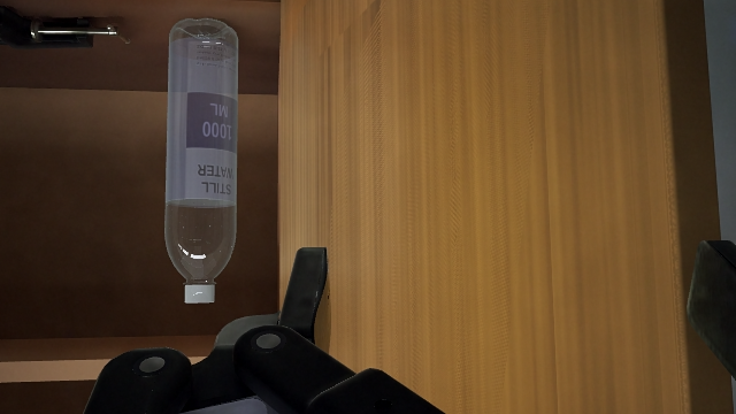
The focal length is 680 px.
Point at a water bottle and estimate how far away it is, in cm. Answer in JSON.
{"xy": [190, 222], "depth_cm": 66.6}
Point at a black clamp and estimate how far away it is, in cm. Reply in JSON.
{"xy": [81, 37], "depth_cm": 68.7}
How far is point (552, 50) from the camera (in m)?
0.26
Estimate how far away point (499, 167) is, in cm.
29.1
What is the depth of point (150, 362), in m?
0.11
